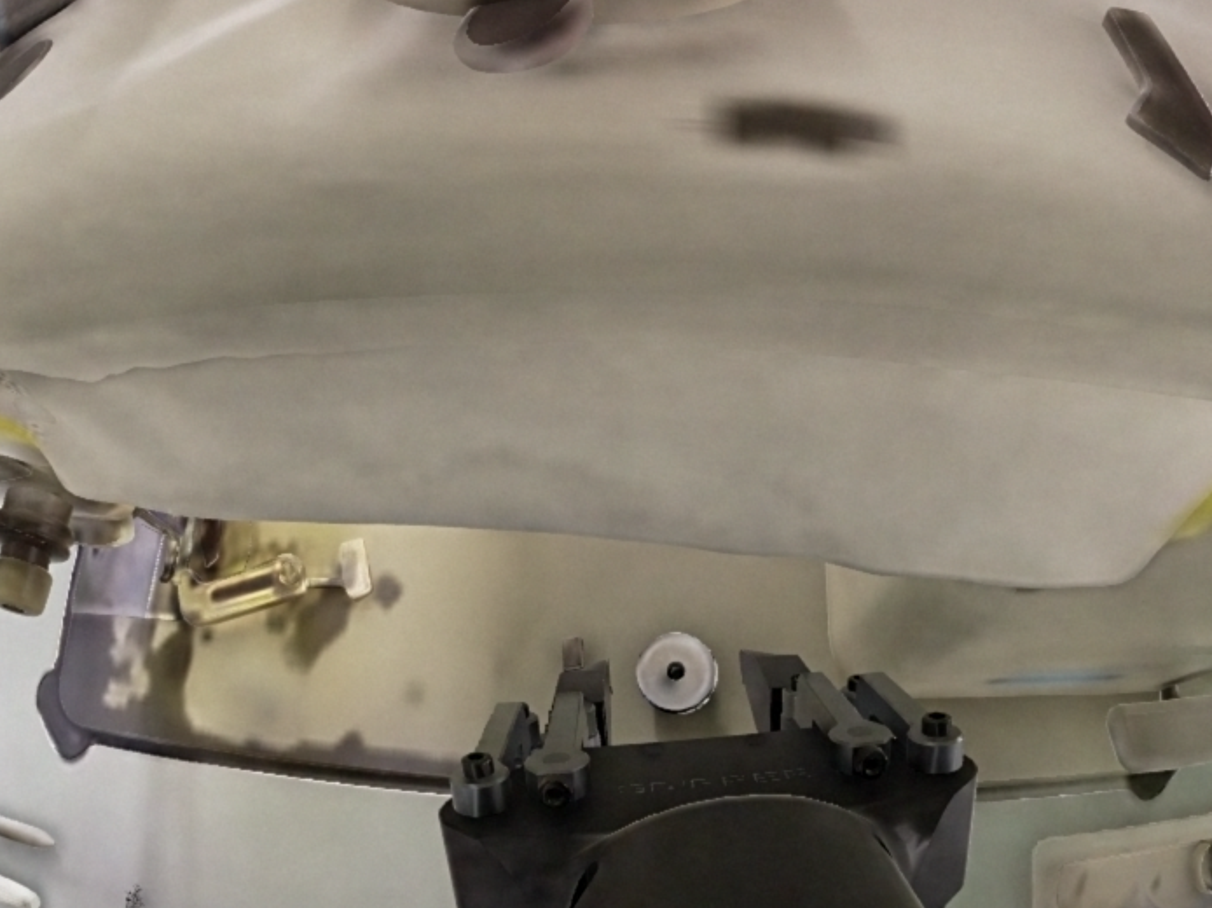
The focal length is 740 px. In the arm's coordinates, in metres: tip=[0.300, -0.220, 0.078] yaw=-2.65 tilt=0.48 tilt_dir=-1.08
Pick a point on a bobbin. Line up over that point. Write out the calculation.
Bobbin: at (690, 655)
Where the gripper would land: (670, 677)
Offset right in the image ≈ 0.007 m
Offset up in the image ≈ 0.003 m
Image right, in the arm's axes = (cos(yaw), sin(yaw)) = (cos(-2.65), sin(-2.65)) = (-0.882, -0.472)
Image up, in the arm's axes = (-sin(yaw), cos(yaw)) = (0.472, -0.882)
Move = offset right × image right + offset up × image up = 0.007 × (-0.882, -0.472) + 0.003 × (0.472, -0.882) = (-0.005, -0.006) m
Goal = tip + move = (0.300, -0.220) + (-0.005, -0.006) = (0.295, -0.226) m
Distance to move = √((-0.005)² + (-0.006)²) = 0.008 m
Lined up already (within 0.02 m)? 0.008 < 0.02, so yes
